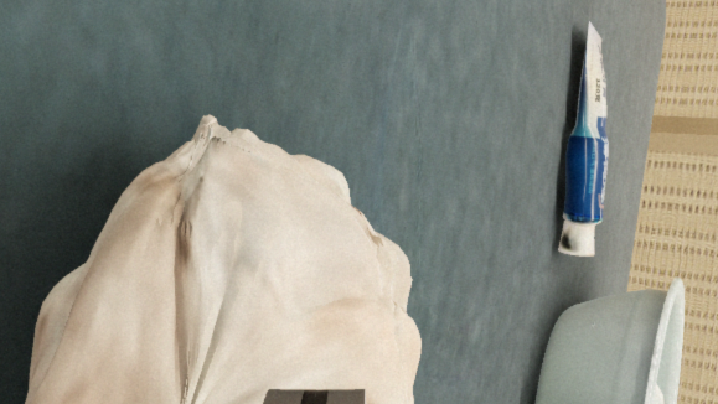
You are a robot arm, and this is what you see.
Any idea how far the surface at (339, 71) is from the pale blue basin at (573, 390)?
Answer:
15.9 in
What's the distance from my viewpoint to the pale blue basin at (573, 390)?
Answer:
22.5 in
Along the viewing direction, how far away is the surface at (645, 346)?
Answer:
21.9 in
Depth to the surface at (87, 129), please.
Answer:
7.1 in
At what distance from the camera does the surface at (377, 280) appear?
Answer:
6.4 in
